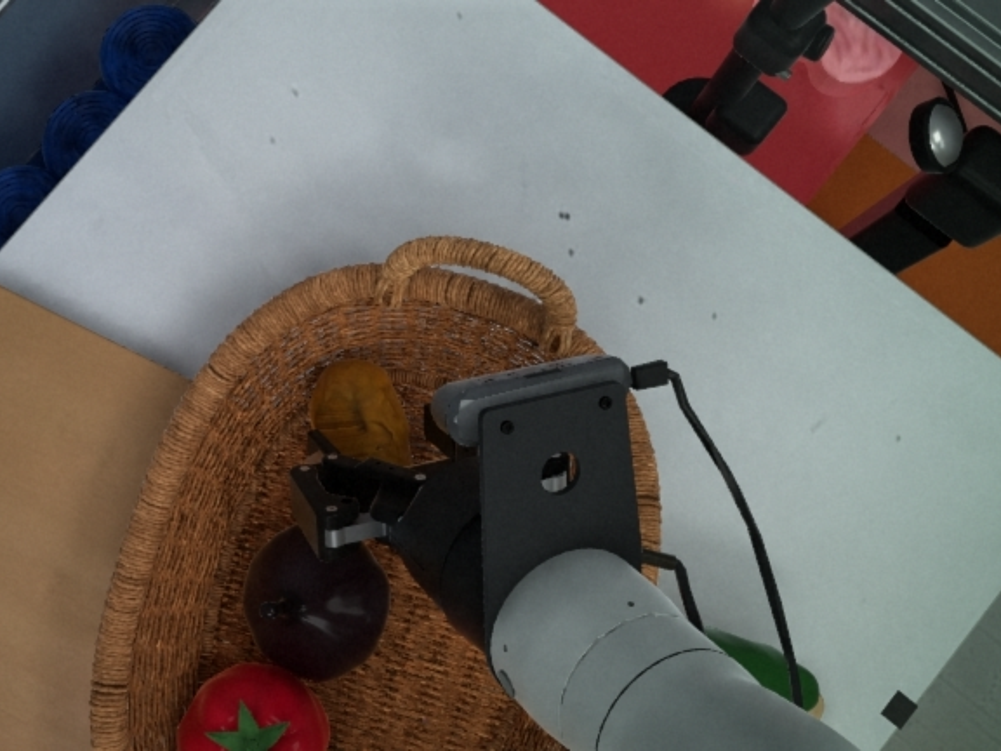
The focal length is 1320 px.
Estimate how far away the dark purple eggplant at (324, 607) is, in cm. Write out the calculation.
Physical size ≈ 8.4 cm
Opposite edges: (243, 586), (385, 623)
Apparent size = sqrt((385 - 243)^2 + (623 - 586)^2) = 147 px
Depth = focal length * physical size / apparent size = 1320 * 8.4 / 147 = 75.4 cm
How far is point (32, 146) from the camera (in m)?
1.302
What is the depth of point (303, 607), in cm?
70.7
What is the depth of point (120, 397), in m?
0.807
